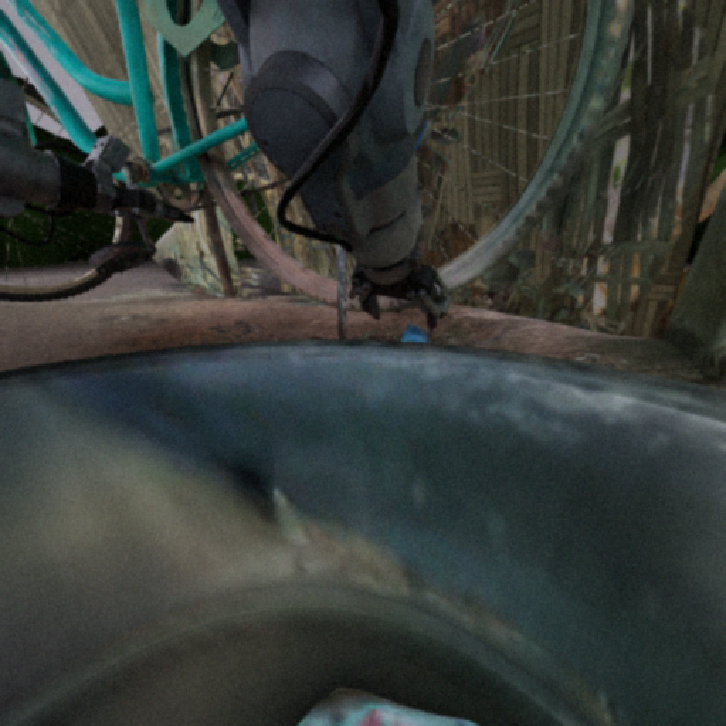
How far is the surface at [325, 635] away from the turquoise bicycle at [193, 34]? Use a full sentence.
Going straight from the surface at [325, 635] to the turquoise bicycle at [193, 34] covers 71.8 cm.

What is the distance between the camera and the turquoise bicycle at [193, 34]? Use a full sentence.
Measured from the camera, the turquoise bicycle at [193, 34] is 45.8 cm away.

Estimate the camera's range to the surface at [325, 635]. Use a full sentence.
The surface at [325, 635] is at a depth of 15.0 cm.

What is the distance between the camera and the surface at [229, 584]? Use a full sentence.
The surface at [229, 584] lies at roughly 15.7 cm from the camera.

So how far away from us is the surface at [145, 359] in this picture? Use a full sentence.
The distance between the lens and the surface at [145, 359] is 15.5 cm.

